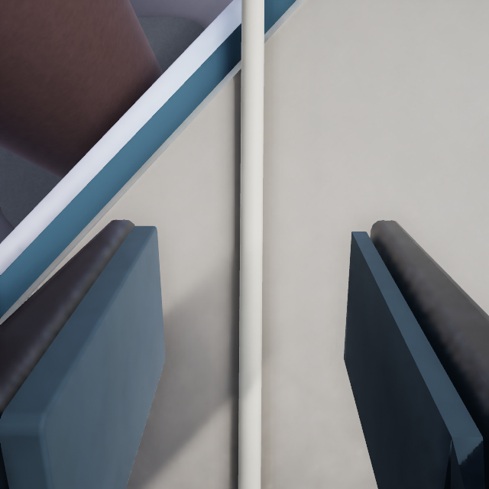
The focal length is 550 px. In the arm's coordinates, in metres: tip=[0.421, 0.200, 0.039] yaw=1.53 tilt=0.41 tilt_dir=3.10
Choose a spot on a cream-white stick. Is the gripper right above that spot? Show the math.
Cream-white stick: pixel (253, 274)
Going straight down, the gripper lands at: (254, 290)
Gap right in the picture ~ -0.001 m
Gap up in the picture ~ 0.003 m
Picture right, in the arm's axes = (cos(yaw), sin(yaw)) = (cos(1.53), sin(1.53)) = (0.041, 0.999)
Picture up, in the arm's axes = (-sin(yaw), cos(yaw)) = (-0.999, 0.041)
Move = gap right * picture right + gap up * picture up = -0.001 * (0.041, 0.999) + 0.003 * (-0.999, 0.041) = (-0.003, -0.001) m
Target = tip + move = (0.421, 0.200) + (-0.003, -0.001) = (0.418, 0.199) m
Length of the move = sqrt((-0.003)**2 + (-0.001)**2) = 0.003 m
Lined up (within 0.02 m)? 0.003 < 0.02, so yes
